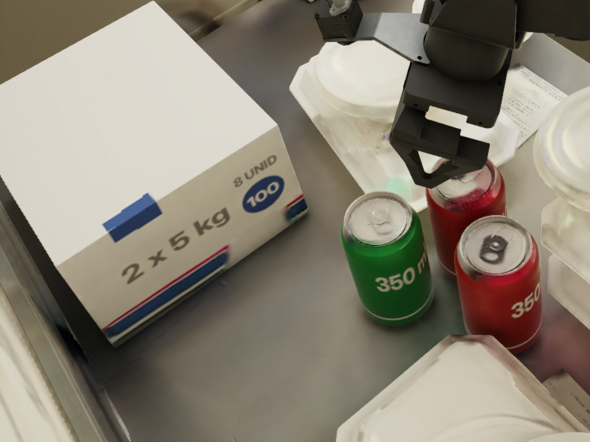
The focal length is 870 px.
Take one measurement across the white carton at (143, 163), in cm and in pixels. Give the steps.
Actual size ≈ 27.9 cm
Endpoints: (63, 49), (221, 273)
Apparent size = √((221 − 63)² + (273 − 49)²) = 274 px
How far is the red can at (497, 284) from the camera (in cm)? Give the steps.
Actual size ≈ 6.4 cm
Endpoints: (458, 286), (541, 283)
Apparent size = √((541 − 458)² + (286 − 283)²) = 83 px
Distance = focal length × actual size ÷ apparent size = 870 × 6.4 ÷ 83 = 67.1 cm
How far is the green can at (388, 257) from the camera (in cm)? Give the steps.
Actual size ≈ 6.5 cm
Endpoints: (349, 268), (426, 248)
Apparent size = √((426 − 349)² + (268 − 248)²) = 80 px
Distance = focal length × actual size ÷ apparent size = 870 × 6.5 ÷ 80 = 70.7 cm
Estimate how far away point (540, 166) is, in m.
0.631
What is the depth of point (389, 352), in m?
0.742
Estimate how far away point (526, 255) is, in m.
0.653
